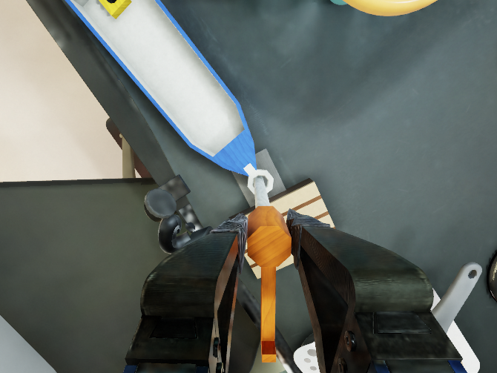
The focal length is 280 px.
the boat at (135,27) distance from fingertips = 24.0 centimetres
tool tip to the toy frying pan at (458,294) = 23.7 centimetres
